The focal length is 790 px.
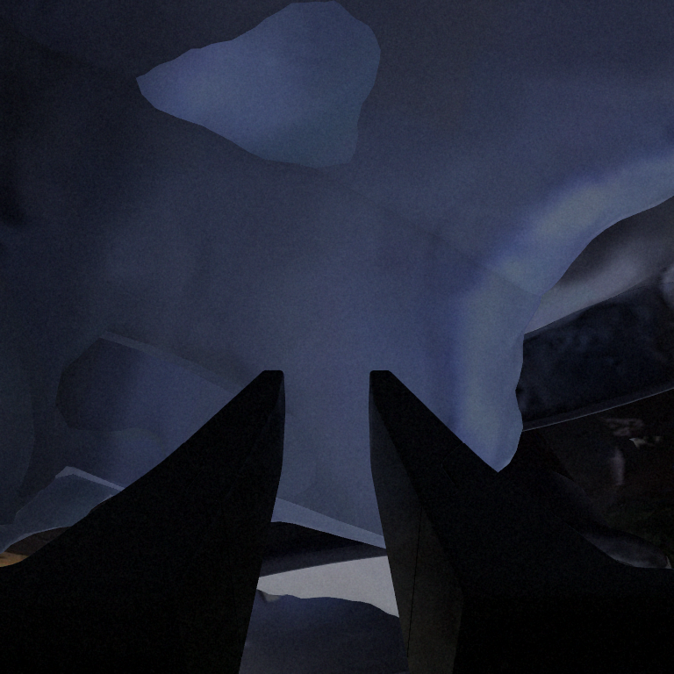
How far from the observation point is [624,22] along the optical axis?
0.598ft

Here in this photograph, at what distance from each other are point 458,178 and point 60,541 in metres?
0.161

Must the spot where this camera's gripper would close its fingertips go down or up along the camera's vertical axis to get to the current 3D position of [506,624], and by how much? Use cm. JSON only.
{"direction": "down", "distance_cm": 2.3}

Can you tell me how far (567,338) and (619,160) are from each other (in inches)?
5.71

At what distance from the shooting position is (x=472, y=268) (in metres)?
0.251

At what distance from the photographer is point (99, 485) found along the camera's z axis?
9.30 inches

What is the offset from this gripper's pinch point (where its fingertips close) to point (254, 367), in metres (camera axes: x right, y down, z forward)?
(-0.023, 0.000, 0.078)

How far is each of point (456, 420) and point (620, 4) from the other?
5.36 inches

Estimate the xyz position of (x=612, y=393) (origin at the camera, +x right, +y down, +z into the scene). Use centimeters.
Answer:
(12.2, 2.5, 35.2)

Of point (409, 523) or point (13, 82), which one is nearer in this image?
point (409, 523)

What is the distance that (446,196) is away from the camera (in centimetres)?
23.1

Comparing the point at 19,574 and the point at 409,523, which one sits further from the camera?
the point at 409,523

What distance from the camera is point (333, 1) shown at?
181 mm

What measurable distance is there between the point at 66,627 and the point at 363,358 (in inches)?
6.47

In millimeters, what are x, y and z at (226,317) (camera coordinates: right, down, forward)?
(-32, -6, 230)

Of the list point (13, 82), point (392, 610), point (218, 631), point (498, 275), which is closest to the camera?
point (218, 631)

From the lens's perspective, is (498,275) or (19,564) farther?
(498,275)

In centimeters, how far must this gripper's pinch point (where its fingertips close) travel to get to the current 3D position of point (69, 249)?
7.5

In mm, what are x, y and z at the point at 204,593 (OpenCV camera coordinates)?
(-17, 32, 100)

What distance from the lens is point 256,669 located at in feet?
2.999

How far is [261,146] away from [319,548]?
33.2 cm

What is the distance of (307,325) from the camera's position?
0.779ft

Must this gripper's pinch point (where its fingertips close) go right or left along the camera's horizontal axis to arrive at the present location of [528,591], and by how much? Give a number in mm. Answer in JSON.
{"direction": "right", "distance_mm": 23}

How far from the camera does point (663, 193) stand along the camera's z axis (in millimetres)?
221

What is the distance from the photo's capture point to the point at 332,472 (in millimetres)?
251

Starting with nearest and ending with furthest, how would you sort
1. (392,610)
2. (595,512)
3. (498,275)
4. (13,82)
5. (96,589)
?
(96,589), (13,82), (498,275), (595,512), (392,610)

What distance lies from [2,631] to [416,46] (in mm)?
155
